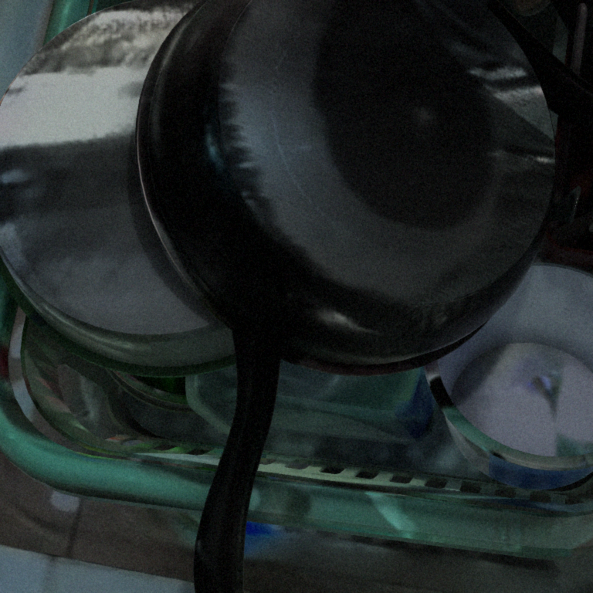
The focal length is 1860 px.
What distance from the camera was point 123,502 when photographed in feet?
2.93

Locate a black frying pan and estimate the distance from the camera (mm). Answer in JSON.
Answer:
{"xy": [269, 113], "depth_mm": 830}

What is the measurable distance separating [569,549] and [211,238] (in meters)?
0.22

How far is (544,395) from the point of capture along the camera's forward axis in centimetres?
95.4

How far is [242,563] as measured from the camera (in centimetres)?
85.0

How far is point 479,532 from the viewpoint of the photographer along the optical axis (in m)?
0.86

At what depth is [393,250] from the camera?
83.6 cm

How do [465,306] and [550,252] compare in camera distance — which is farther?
[550,252]

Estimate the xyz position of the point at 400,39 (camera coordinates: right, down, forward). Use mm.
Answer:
(48, -120, 869)

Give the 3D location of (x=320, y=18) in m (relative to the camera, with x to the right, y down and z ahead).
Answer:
(0.011, -0.128, 0.855)

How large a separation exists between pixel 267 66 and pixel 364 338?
130mm

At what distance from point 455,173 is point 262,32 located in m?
0.11

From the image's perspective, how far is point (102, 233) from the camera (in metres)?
0.88

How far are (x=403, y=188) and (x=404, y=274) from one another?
1.64 inches

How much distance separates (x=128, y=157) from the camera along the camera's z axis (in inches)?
35.12

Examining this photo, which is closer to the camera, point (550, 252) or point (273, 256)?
point (273, 256)

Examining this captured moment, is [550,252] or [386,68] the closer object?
[386,68]

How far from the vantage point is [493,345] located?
966 mm
